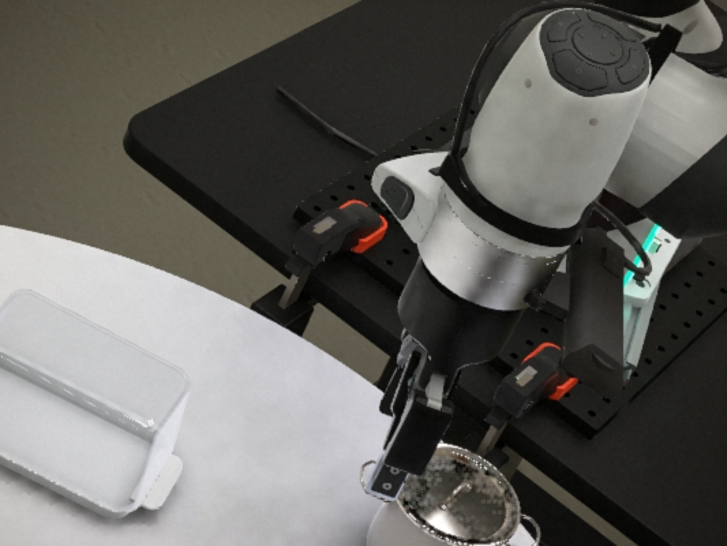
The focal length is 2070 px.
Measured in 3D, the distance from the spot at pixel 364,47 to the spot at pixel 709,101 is 69 cm.
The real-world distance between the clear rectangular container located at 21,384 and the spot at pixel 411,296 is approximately 26 cm.
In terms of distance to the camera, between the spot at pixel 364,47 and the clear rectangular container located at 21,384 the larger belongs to the spot at pixel 364,47.
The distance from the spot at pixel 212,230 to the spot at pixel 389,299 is 129 cm.
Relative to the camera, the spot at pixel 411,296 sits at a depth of 132 cm.
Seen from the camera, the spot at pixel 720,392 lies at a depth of 172 cm.
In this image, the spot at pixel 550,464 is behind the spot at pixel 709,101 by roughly 31 cm.
